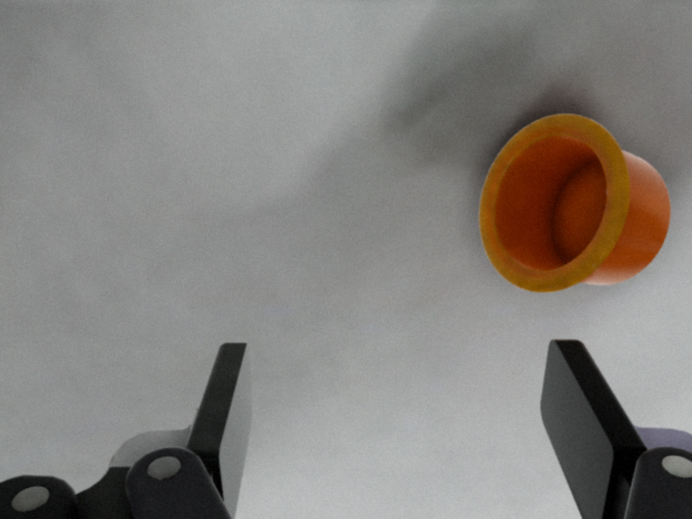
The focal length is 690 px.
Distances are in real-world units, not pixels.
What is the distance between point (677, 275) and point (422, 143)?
0.342 ft

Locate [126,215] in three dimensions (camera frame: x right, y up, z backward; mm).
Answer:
(-75, 15, -238)

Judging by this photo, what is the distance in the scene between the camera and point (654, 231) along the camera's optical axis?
0.19 metres

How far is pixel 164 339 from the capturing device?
264 millimetres

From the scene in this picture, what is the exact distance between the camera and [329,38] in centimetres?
20.8

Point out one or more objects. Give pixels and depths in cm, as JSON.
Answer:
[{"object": "small orange container", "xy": [564, 234], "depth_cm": 22.4}]

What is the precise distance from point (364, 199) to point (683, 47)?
0.352 ft

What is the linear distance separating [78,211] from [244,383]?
12.5 cm

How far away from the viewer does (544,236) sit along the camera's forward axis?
0.23m

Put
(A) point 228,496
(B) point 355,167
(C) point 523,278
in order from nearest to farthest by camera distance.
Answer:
(A) point 228,496, (C) point 523,278, (B) point 355,167

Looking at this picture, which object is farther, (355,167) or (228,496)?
(355,167)

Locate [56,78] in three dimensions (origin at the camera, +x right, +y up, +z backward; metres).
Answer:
(-0.090, 0.056, -0.215)

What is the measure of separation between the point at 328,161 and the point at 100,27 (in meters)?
0.08

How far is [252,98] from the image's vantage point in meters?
0.22

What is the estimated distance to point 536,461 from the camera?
11.43 inches

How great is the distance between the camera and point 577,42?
20.7 centimetres

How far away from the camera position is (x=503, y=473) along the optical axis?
0.964 feet

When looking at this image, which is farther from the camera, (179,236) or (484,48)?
(179,236)
